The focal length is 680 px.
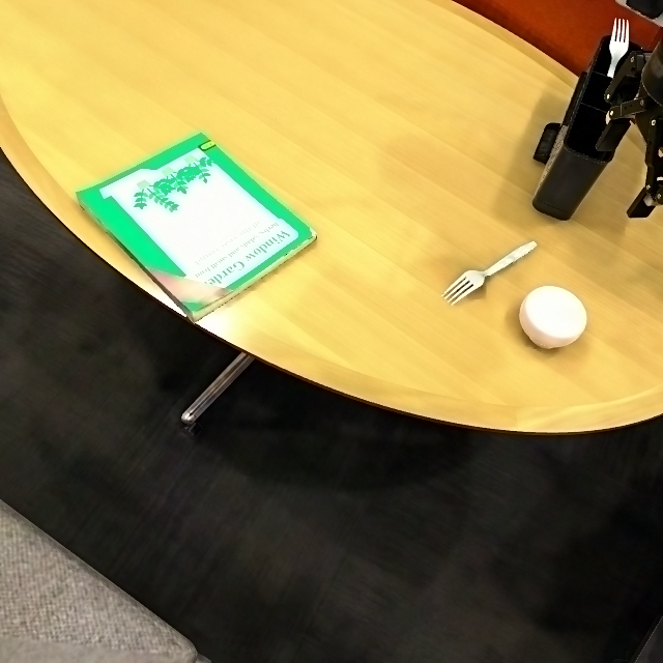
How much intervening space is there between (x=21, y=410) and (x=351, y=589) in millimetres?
685

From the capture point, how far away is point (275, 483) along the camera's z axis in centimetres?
124.2

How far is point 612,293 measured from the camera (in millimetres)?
855

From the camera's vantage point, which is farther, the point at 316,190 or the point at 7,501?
the point at 7,501

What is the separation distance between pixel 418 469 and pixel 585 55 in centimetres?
85.9

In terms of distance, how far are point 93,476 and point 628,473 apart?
101.4 centimetres

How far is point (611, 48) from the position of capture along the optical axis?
948 millimetres

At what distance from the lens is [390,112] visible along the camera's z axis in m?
0.990

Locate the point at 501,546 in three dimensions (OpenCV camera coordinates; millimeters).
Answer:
(308, 389, 1228)

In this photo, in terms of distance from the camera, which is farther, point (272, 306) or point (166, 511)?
point (166, 511)

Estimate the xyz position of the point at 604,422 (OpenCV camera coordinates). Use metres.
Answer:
(0.305, 0.101, 0.757)

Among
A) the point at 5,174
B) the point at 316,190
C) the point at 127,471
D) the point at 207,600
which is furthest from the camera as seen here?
the point at 5,174

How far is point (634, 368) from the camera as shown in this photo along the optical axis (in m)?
0.799

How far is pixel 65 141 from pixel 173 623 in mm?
759

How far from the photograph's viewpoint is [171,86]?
97.1cm

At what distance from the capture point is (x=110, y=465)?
4.017 ft

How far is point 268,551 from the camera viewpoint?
1.177m

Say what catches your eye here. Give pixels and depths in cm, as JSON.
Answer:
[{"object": "utensil", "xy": [473, 275], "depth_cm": 82.7}]
